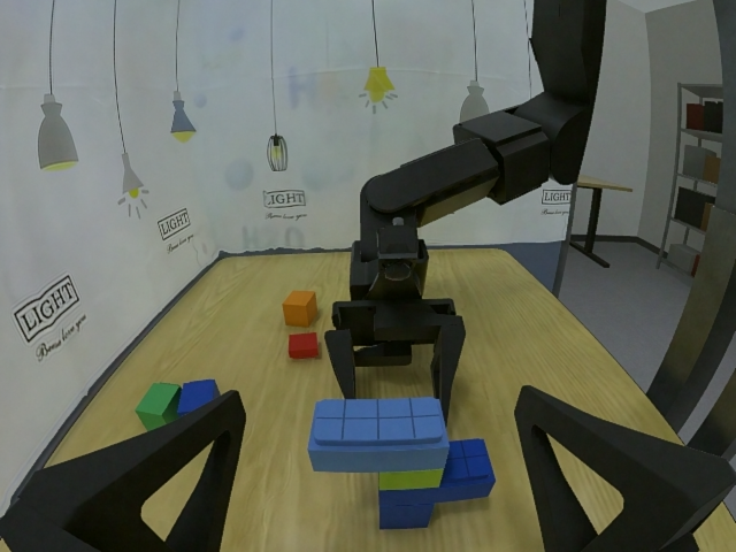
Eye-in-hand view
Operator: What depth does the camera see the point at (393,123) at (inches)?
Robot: ~21.0 in
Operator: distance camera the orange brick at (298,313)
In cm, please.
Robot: ~39.5 cm
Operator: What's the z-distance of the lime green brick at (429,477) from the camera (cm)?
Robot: ~14.1 cm
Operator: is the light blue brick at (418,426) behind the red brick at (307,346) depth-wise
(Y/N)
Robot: N
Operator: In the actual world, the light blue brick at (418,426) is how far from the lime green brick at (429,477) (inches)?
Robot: ~1.3 in
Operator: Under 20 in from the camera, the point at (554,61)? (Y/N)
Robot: Y
